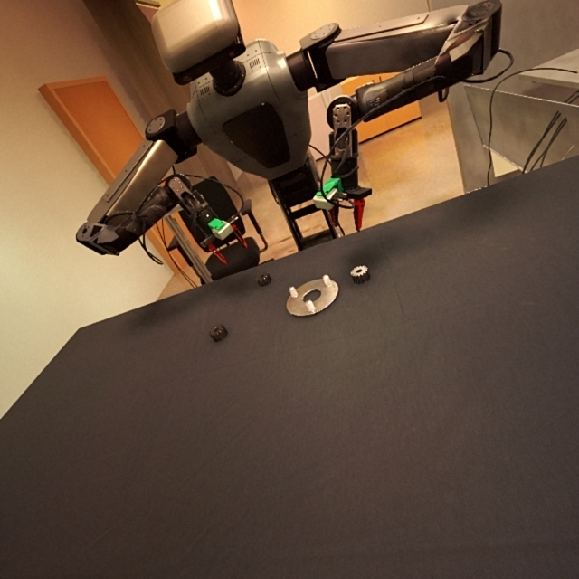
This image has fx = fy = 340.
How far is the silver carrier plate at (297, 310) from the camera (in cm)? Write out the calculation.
Physical span: about 13.7 cm
Opposite edges: (286, 306), (339, 289)
Apparent span = sqrt((339 - 286)^2 + (306 - 289)^2) = 56 px
Distance = focal length * physical span / apparent span = 340 * 13.7 / 56 = 83.2 cm
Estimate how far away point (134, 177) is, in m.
0.914
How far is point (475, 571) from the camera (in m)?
0.341
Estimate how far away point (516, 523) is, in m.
0.356
